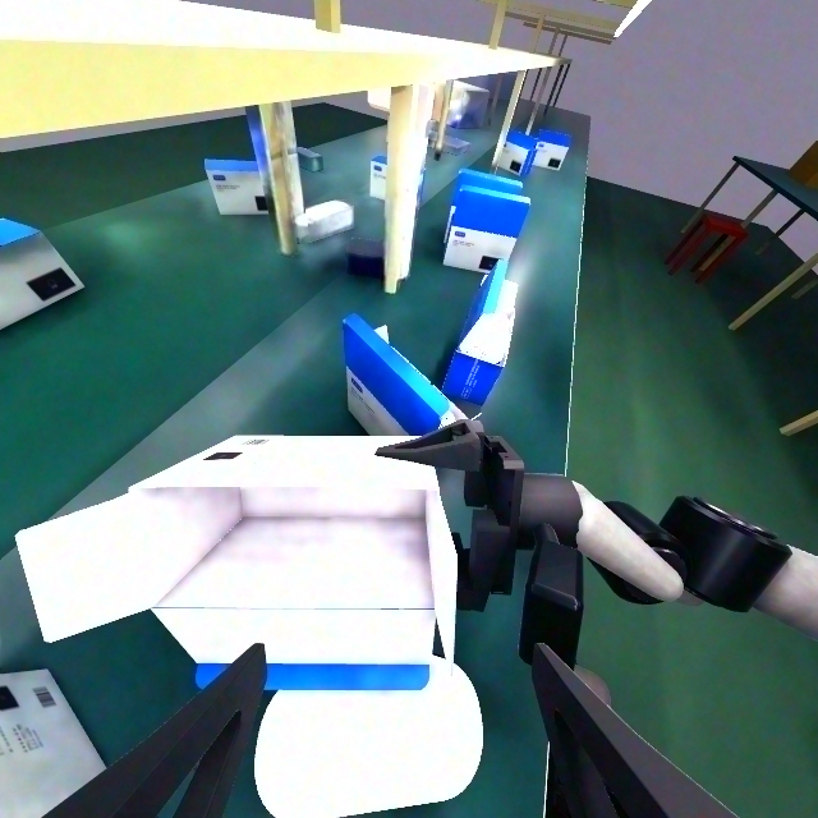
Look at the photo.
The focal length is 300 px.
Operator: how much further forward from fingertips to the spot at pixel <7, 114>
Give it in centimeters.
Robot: 8.3
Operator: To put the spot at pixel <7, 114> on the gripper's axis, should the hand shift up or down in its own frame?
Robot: up
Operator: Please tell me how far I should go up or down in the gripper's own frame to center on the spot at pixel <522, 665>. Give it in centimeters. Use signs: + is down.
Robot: 25.2
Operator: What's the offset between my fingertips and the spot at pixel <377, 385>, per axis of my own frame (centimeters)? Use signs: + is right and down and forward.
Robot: (-3.6, -5.5, 29.2)
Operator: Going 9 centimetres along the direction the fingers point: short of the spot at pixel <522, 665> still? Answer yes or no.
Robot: yes
